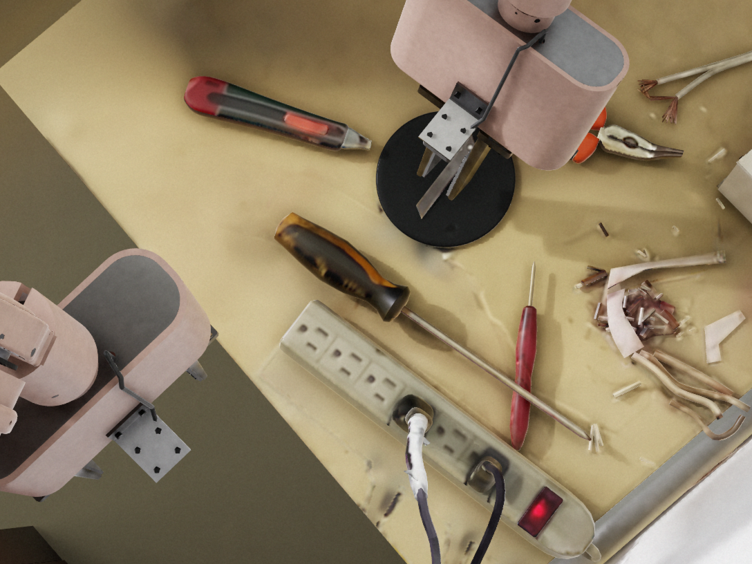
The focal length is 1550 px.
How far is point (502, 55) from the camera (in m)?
0.99
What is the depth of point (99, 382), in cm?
79.9
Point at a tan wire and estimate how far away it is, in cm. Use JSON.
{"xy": [648, 357], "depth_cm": 116.1}
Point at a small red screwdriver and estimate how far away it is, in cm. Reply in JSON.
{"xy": [524, 371], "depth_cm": 115.5}
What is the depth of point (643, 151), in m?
1.18
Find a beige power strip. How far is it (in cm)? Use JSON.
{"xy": [453, 456], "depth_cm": 112.6}
